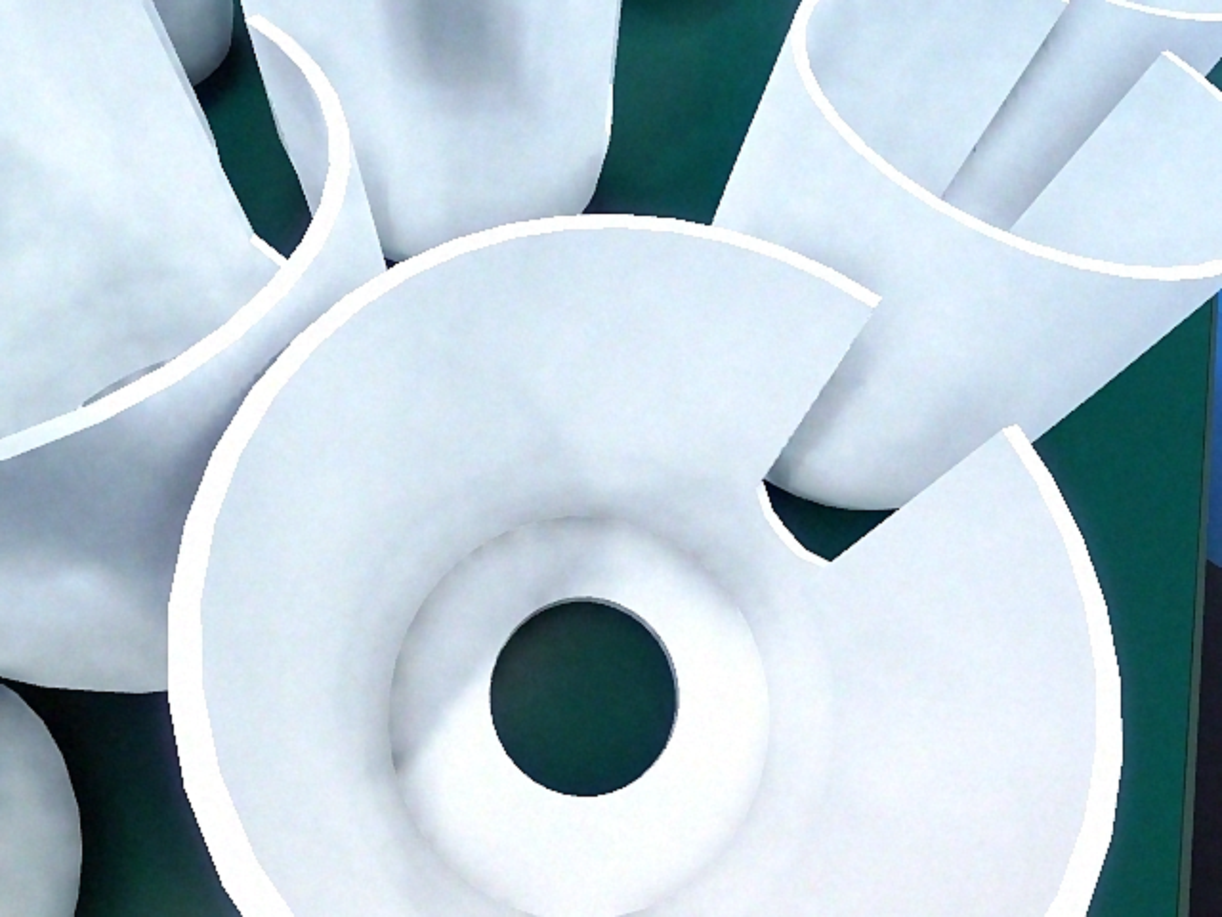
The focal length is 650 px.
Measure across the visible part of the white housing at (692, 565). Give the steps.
Real span ≈ 7.6 cm
Opposite edges: (178, 565), (1091, 565)
Span in pixels = 1091 − 178 = 913 px
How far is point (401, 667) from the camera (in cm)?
11.4
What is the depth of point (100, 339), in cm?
12.8
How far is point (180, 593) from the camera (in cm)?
4.7
